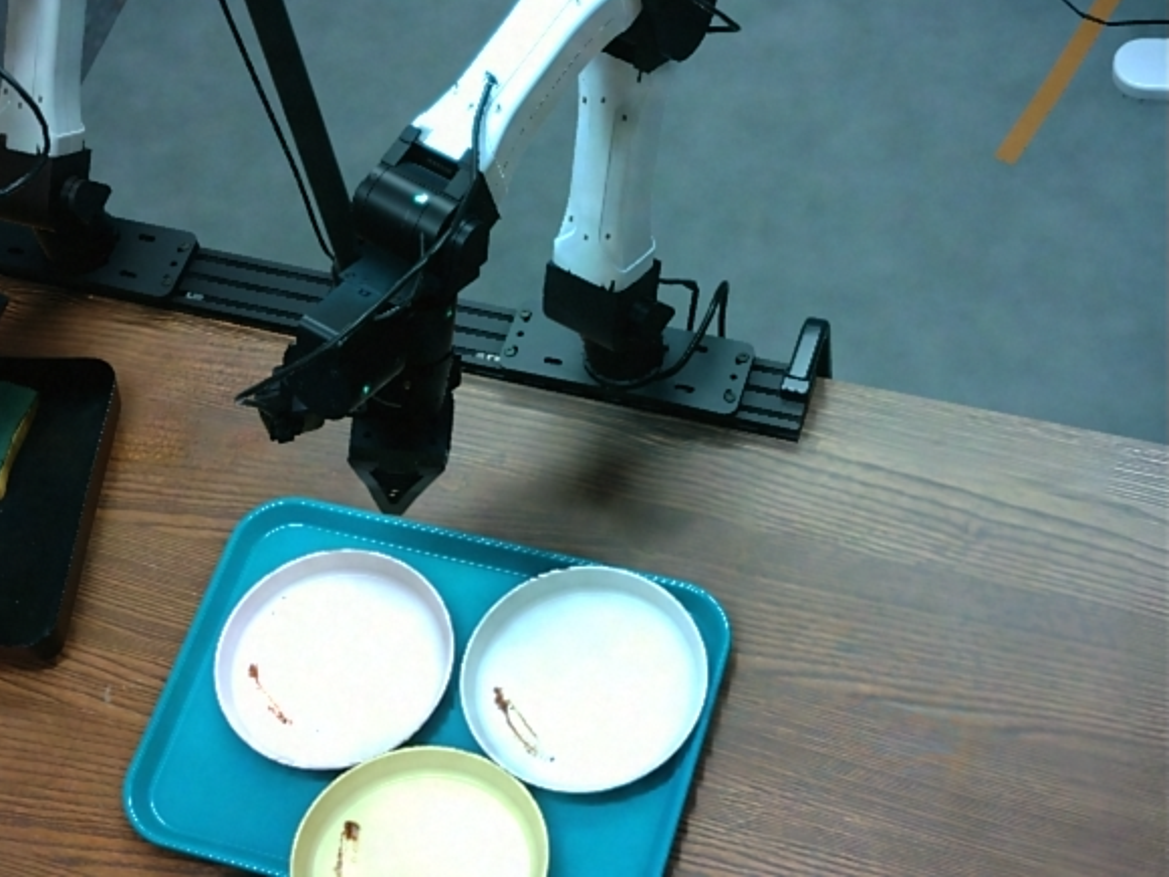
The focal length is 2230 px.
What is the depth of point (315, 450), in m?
1.824
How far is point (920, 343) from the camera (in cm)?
267.3
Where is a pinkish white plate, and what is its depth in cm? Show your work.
Pixel: (335, 670)
Edges: (216, 660), (453, 660)
Size in pixels = 453 - 216 = 237 px
Physical size ≈ 18.3 cm
Distance from the camera = focal length × physical size / size in pixels = 2230 × 18.3 / 237 = 172.2 cm
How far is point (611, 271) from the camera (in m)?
1.646
